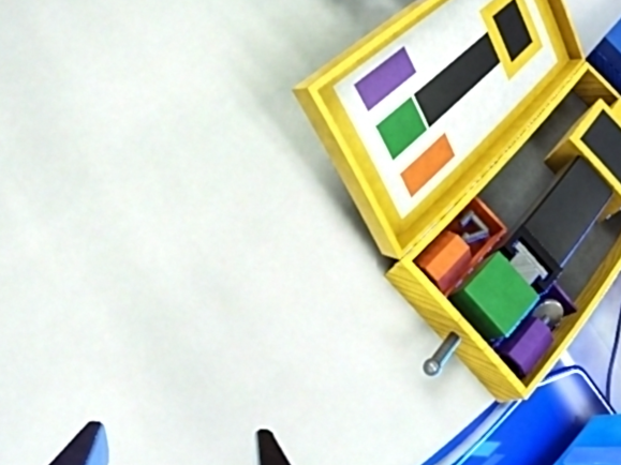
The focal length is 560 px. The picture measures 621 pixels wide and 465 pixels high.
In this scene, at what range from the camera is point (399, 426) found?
8.51 inches

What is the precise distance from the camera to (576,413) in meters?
0.843

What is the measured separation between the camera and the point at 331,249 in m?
0.235

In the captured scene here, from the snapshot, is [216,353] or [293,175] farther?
[293,175]

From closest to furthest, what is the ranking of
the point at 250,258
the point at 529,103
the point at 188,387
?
1. the point at 188,387
2. the point at 250,258
3. the point at 529,103

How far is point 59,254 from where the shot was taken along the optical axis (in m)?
0.216

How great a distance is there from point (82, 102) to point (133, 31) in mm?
47

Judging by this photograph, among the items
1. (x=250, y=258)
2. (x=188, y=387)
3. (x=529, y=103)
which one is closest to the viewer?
(x=188, y=387)

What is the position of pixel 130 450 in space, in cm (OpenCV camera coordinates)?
(-6.7, 8.5, 19.7)

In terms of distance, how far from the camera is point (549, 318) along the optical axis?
0.227 m

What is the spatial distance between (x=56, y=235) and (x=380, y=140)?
0.138m

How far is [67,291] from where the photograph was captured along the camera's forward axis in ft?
0.695

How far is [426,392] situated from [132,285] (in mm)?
128

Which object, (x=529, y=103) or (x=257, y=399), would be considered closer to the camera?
(x=257, y=399)

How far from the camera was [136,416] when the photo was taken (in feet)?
0.661

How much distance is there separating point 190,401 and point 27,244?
0.095m

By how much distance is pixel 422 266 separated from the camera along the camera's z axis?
217 mm

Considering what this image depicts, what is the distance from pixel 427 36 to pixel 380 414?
5.96 inches

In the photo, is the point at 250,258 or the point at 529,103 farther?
the point at 529,103

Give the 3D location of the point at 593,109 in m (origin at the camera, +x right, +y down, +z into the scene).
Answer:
(0.139, -0.056, 0.245)

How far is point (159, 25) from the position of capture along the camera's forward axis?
0.259 metres

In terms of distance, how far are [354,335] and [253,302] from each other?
43 millimetres

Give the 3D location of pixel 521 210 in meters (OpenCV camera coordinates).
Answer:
(0.099, -0.009, 0.251)
